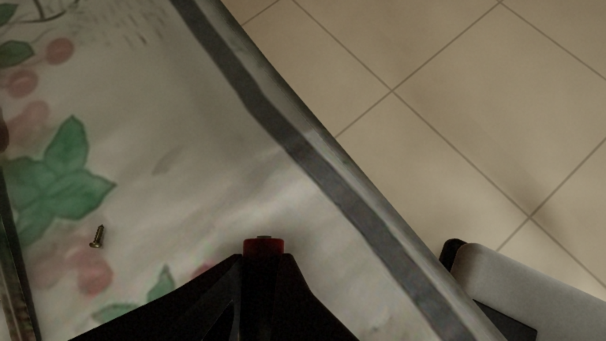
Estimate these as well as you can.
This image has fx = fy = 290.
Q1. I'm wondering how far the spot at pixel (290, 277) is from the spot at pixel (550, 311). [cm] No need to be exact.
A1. 87 cm.

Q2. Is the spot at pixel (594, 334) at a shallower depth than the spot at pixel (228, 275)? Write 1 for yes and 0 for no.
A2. 0

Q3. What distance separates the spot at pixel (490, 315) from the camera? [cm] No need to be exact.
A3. 65 cm.

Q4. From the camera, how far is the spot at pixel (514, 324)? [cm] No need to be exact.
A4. 65 cm.

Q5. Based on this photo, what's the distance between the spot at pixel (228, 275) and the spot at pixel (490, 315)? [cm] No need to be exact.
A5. 79 cm.

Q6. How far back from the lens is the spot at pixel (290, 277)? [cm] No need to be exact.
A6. 7 cm.

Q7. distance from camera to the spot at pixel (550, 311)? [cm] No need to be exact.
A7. 66 cm.

